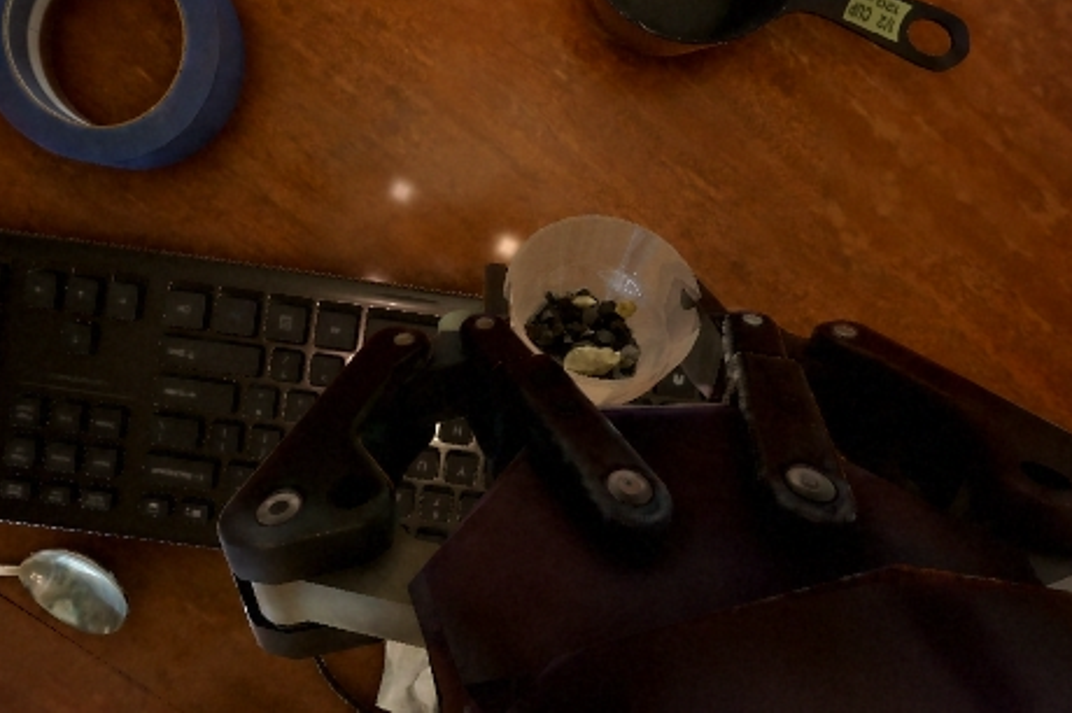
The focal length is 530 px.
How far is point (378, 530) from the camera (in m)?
0.074
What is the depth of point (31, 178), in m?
0.259
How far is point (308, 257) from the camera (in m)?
0.264
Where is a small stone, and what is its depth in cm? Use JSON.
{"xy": [602, 357], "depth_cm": 15.8}
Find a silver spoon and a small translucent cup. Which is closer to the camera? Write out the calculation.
Silver spoon: at (92, 606), depth: about 27.2 cm
Small translucent cup: at (618, 276), depth: about 16.9 cm
Depths: 16.9 < 27.2
Closer to the camera: small translucent cup
